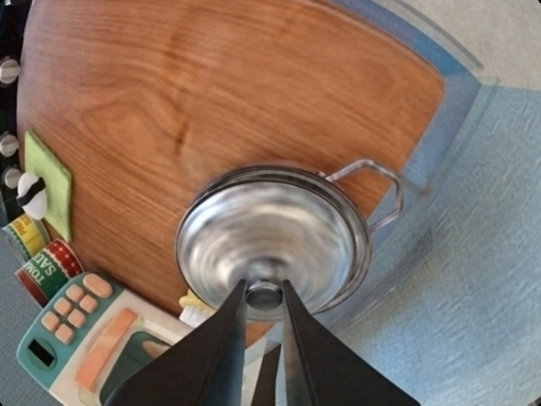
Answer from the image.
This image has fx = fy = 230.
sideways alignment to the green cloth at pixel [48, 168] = 22 cm left.
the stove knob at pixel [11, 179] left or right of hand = Left.
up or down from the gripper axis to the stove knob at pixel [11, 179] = Up.
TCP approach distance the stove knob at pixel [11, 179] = 7 cm.
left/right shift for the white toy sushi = 24 cm left.
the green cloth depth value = 15 cm.
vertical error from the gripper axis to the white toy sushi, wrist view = 4 cm up.
